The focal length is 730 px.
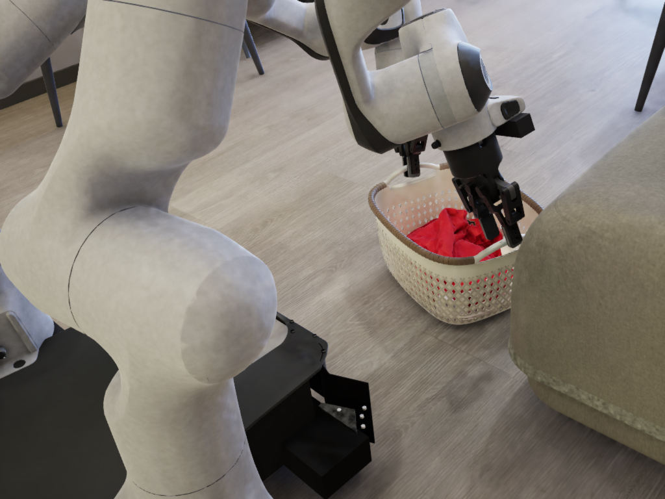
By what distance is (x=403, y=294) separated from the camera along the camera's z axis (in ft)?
4.168

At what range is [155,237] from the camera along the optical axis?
19.61 inches

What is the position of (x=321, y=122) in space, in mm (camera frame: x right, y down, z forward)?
(-30, -333, 1910)

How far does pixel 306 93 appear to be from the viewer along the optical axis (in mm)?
2085

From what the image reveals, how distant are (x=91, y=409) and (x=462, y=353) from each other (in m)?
0.551

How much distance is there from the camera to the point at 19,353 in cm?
100.2

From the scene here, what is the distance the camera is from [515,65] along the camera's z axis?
2.091m

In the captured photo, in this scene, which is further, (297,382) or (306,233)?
(306,233)

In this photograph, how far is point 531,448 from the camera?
0.967 metres

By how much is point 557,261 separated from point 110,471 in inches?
21.97

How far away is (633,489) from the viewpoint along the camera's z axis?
2.948ft

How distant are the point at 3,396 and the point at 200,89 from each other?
2.089 ft

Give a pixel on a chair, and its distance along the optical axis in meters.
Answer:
(50,86), 2.005 meters

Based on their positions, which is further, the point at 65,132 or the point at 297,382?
the point at 297,382

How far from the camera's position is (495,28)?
7.811 ft

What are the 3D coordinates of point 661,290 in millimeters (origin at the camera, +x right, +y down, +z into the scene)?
(339, 42, 750)

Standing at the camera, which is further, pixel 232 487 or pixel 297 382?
pixel 297 382

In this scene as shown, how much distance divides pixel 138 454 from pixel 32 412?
0.386 m
